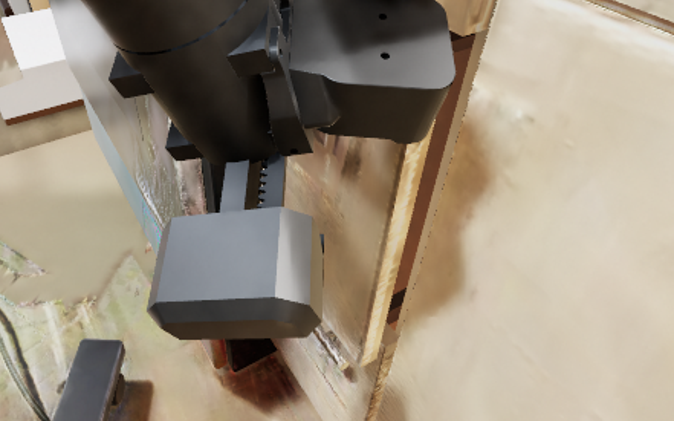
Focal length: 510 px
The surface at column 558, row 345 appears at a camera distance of 0.309 m.
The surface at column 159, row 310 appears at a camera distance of 0.172 m.
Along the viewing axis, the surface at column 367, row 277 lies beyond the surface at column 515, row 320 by 0.057 m.
